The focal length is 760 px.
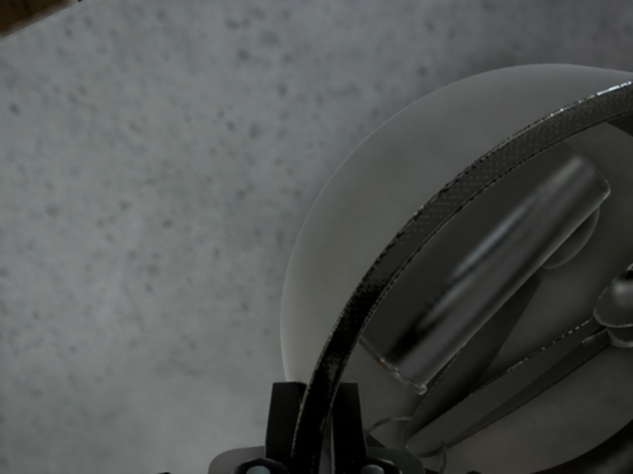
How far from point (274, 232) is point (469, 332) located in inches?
3.68

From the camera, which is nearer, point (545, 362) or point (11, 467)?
point (545, 362)

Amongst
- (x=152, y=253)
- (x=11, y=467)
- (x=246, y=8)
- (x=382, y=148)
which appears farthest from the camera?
(x=11, y=467)

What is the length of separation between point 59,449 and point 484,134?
225 millimetres

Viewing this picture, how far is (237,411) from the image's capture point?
1.011ft

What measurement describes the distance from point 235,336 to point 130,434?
0.197ft

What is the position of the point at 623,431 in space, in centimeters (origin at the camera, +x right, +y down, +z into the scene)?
(11.2, 7.1, 27.5)

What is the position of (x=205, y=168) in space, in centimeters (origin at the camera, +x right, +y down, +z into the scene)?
(-4.0, -2.5, 27.5)

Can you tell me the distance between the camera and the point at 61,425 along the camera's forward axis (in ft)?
0.984

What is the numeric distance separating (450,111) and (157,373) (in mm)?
167

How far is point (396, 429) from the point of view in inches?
10.30

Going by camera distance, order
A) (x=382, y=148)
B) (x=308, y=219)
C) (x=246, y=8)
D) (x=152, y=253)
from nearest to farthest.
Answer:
(x=382, y=148), (x=308, y=219), (x=246, y=8), (x=152, y=253)

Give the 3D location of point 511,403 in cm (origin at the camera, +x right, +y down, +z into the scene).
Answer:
(6.7, 5.8, 26.1)

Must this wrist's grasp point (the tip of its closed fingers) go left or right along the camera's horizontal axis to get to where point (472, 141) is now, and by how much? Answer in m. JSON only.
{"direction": "right", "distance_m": 0.034}

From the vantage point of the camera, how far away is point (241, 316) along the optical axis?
29.5 centimetres

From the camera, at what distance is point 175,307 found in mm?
290

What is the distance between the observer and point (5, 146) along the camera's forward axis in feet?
0.864

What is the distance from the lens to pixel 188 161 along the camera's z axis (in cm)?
27.3

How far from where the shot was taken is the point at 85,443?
0.304m

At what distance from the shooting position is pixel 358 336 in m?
0.144

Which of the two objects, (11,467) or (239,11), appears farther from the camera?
(11,467)

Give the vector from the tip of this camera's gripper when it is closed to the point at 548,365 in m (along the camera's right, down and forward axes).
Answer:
(0.075, -0.004, 0.053)

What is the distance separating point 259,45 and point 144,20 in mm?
39

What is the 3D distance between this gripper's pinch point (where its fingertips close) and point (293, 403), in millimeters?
18

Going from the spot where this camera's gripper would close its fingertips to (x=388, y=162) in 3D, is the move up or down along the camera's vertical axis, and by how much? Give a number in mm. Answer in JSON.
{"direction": "up", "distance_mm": 65}

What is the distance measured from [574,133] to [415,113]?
75 mm

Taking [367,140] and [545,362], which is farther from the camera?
[545,362]
